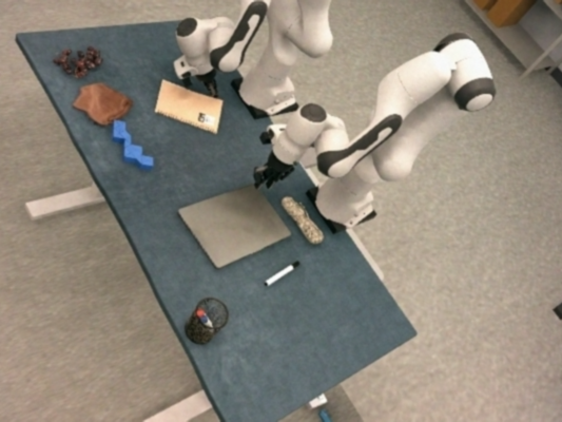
A string stretched from the grey laptop seen at (235, 214) to the brown cloth seen at (111, 108) would measure 0.50 metres.
As for the black mesh pen cup seen at (193, 328) and the brown cloth seen at (111, 108), the farther away is the brown cloth.
Between the surface at (446, 58) and the grey laptop seen at (235, 214), the greater distance from the camera belongs to the grey laptop seen at (235, 214).
In this image, the depth of the surface at (284, 130) is roughly 1.74 metres.
In camera coordinates, the surface at (208, 29) has a depth of 1.88 metres.
